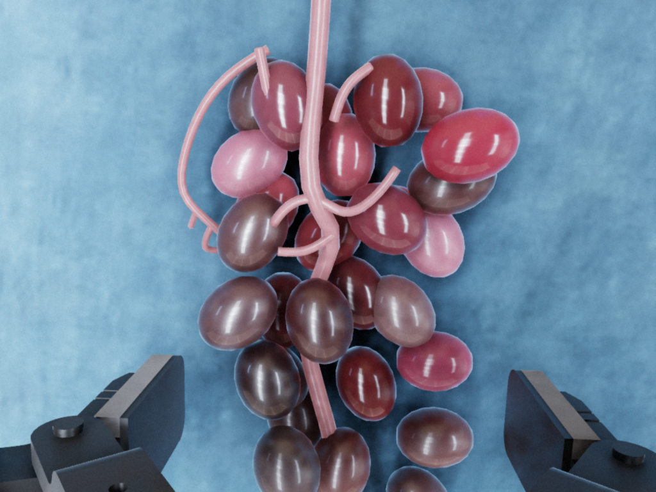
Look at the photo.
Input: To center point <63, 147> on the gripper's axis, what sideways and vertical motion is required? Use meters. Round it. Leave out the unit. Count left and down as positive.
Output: (0.08, -0.06)
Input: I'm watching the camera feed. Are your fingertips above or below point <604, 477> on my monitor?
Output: Above.
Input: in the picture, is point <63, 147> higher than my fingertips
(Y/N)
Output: Y.
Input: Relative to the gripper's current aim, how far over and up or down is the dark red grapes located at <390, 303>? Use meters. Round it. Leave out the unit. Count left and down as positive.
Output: (-0.01, -0.02)
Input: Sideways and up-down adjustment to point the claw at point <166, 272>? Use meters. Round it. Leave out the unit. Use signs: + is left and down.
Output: (0.05, -0.03)
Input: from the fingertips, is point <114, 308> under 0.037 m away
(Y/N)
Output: N.
